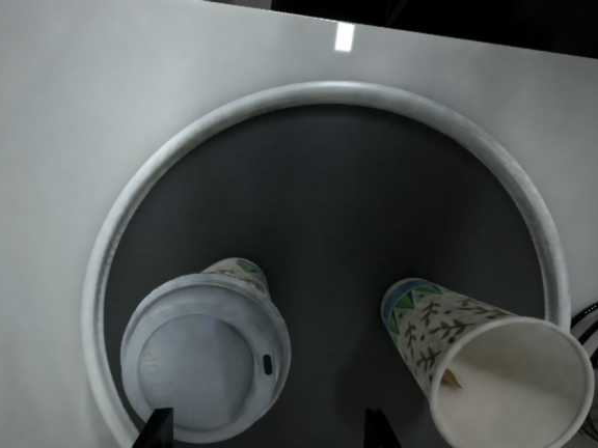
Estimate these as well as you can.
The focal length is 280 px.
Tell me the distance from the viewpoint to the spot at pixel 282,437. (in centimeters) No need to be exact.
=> 28 centimeters
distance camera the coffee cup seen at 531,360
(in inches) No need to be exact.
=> 8 inches
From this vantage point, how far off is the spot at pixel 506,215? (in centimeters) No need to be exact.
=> 27 centimeters
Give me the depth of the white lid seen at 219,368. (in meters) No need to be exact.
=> 0.13 meters
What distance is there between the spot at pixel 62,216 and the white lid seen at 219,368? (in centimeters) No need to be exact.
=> 24 centimeters
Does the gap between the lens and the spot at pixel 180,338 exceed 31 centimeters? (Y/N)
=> N
